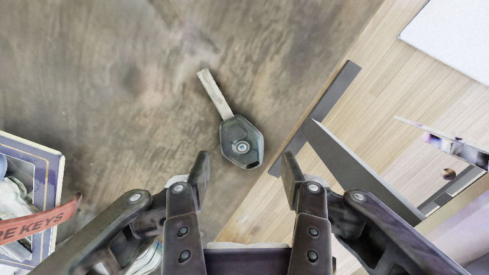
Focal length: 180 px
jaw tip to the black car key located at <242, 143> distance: 1.3 centimeters
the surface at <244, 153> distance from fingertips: 1.1 centimeters
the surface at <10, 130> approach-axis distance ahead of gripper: 2.1 centimeters
